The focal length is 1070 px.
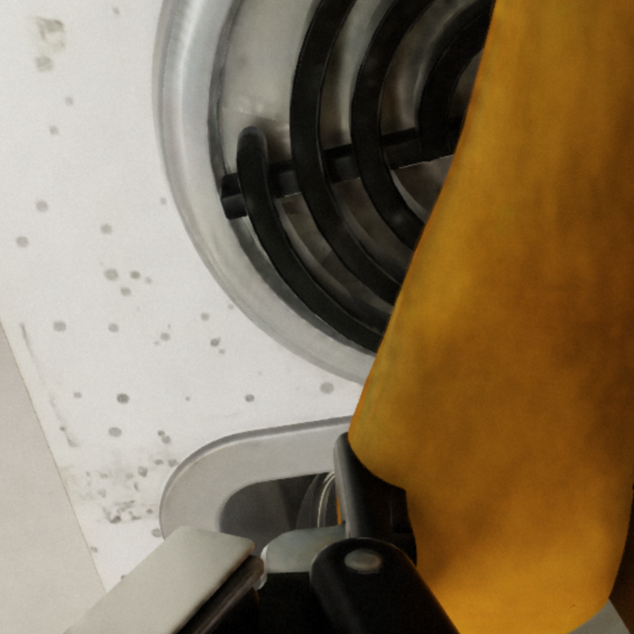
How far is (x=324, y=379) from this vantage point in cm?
24.9

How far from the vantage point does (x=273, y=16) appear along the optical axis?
0.20m

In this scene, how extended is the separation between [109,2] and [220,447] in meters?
0.11

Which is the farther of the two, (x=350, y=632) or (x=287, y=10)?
(x=287, y=10)

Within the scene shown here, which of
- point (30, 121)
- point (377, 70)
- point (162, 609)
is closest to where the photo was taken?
point (162, 609)

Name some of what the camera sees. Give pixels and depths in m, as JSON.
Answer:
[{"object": "orange carrot", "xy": [532, 305], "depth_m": 0.127}]

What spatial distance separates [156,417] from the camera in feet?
0.83

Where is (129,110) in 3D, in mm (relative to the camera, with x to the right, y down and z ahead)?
(-37, -41, 211)

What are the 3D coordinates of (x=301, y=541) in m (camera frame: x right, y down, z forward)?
(-0.002, 0.029, 0.136)

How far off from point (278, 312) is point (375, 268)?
0.080 ft

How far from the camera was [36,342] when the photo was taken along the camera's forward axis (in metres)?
0.24

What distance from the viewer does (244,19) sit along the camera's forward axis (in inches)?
7.76

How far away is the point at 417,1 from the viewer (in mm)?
185

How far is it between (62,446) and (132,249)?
0.06 meters

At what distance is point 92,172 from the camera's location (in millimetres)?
217

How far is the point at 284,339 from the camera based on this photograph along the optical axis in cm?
22.8

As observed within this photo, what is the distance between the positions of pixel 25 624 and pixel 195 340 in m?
0.96
